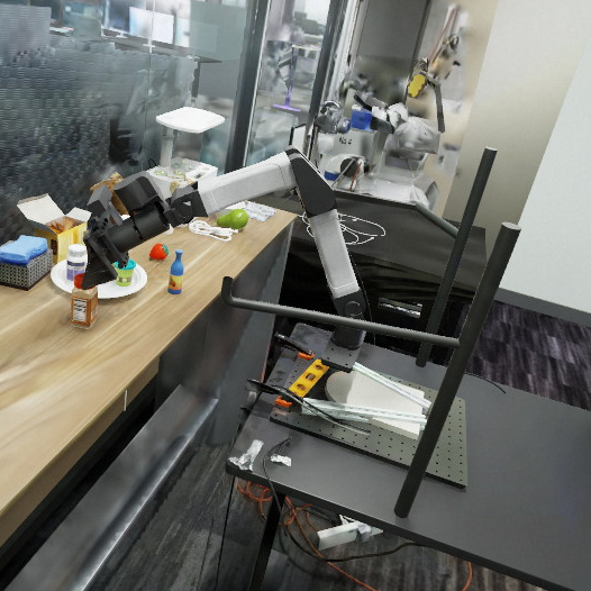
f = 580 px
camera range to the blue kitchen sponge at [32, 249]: 1.24 metres.
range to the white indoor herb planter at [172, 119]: 1.60 metres.
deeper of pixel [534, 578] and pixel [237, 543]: Pixel [237, 543].
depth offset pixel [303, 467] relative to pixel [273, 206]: -1.19 metres.
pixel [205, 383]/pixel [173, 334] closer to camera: Pixel [173, 334].
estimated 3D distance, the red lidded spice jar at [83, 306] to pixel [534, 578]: 0.97 metres.
